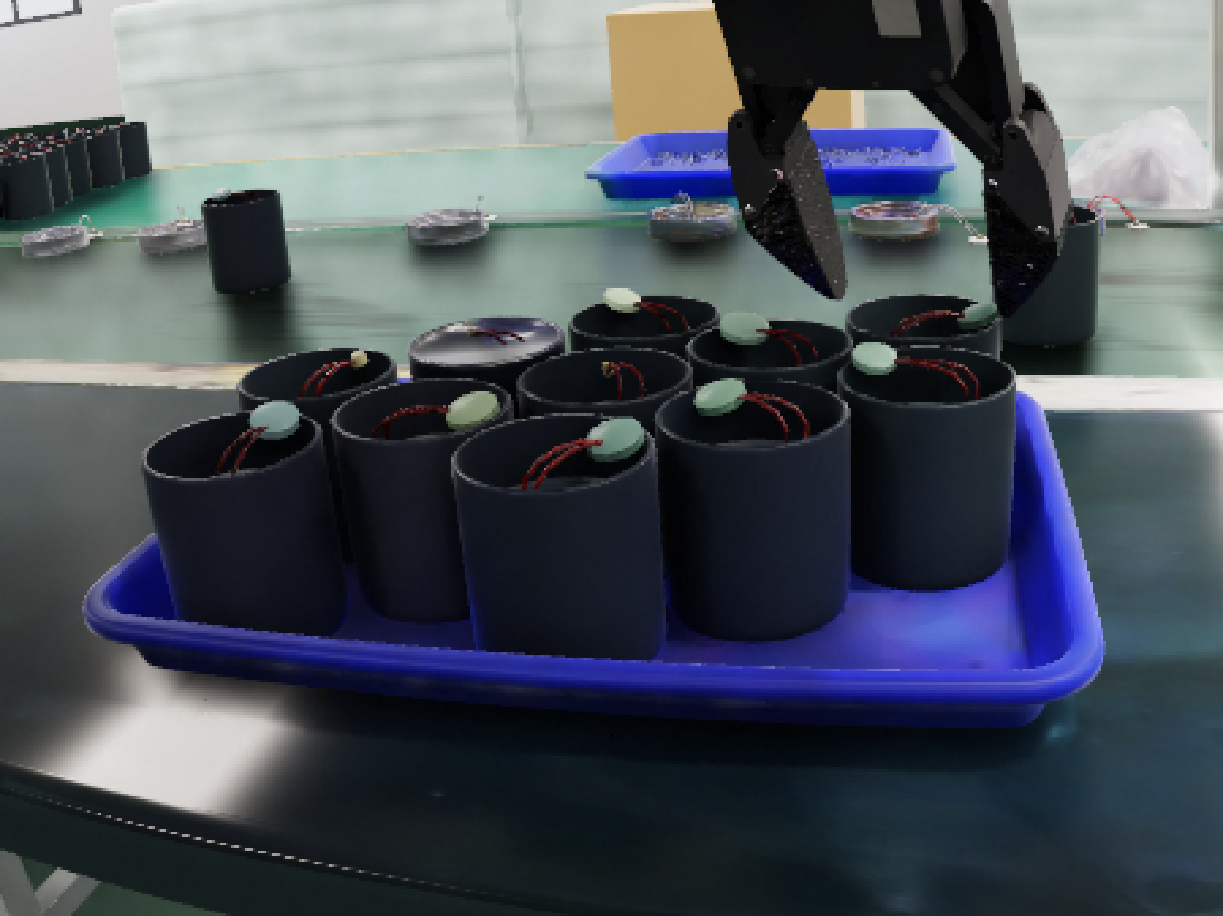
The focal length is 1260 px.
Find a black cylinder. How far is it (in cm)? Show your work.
Location: (536, 512)
Endpoints: (462, 546), (659, 534)
Size in the image = sqrt((659 - 462)^2 + (546 - 534)^2) = 197 px
True size ≈ 6.0 cm
Depth = focal length * true size / size in the image = 1260 * 6.0 / 197 = 38.4 cm
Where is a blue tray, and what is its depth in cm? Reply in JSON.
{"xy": [881, 642], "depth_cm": 38.7}
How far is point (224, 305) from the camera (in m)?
0.900
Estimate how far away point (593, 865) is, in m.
0.304
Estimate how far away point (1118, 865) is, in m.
0.278
